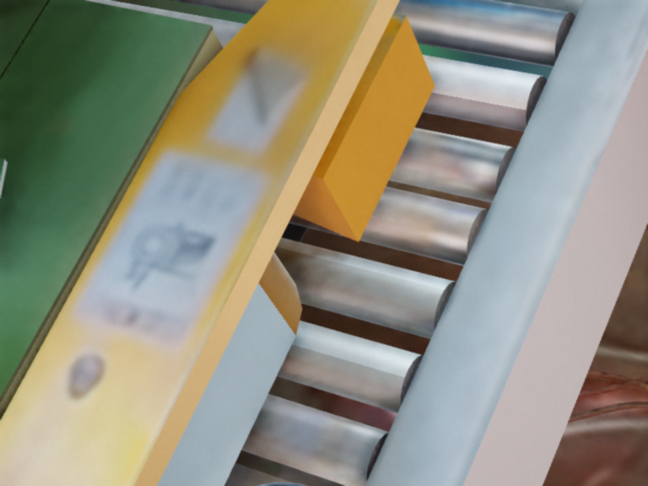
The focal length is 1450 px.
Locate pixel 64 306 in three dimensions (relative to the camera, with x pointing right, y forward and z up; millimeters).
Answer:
(-107, 596, -26)

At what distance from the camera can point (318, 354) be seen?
0.651 m

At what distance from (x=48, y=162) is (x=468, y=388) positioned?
0.683ft

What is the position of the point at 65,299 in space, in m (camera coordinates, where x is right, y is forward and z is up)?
(-0.108, 0.601, -0.023)

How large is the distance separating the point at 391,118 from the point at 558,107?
0.264ft

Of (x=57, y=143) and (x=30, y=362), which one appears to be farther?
(x=57, y=143)

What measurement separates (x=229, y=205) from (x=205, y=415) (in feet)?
0.289

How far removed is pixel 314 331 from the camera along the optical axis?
2.166ft

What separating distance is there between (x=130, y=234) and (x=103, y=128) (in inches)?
2.29

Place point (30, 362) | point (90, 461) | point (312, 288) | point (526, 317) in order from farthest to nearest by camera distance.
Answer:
point (312, 288)
point (526, 317)
point (30, 362)
point (90, 461)

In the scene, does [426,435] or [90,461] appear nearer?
[90,461]

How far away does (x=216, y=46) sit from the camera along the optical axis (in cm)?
65.4

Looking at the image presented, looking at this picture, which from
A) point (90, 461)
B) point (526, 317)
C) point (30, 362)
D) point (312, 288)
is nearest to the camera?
point (90, 461)

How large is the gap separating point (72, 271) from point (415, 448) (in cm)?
16.3

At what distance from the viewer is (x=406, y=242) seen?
67.8cm

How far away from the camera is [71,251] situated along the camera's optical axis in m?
0.606

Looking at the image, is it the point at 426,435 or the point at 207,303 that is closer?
the point at 207,303

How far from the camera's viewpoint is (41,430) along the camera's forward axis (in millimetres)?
569

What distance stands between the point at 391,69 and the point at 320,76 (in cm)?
5.1

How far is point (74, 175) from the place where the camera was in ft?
2.056

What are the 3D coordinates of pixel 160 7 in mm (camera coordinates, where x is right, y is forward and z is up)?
(-104, 920, 150)

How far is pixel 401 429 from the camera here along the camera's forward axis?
0.621m

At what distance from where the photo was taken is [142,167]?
62.1 centimetres
